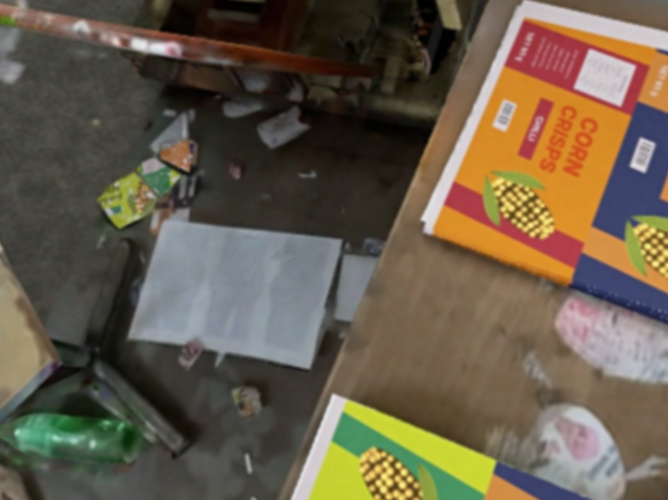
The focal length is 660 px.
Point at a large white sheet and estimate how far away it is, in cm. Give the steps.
Pixel: (266, 290)
Opposite edges: (224, 354), (247, 228)
Size in the image = √((247 − 224)² + (354 − 228)²) = 128 px
Actual size ≈ 30.2 cm
Distance from the camera = focal length × actual size / size in the image = 660 × 30.2 / 128 = 155.7 cm
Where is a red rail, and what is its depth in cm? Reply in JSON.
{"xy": [8, 19], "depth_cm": 90.4}
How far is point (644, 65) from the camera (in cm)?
73.2
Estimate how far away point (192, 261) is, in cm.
157.5
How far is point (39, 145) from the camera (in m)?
1.798
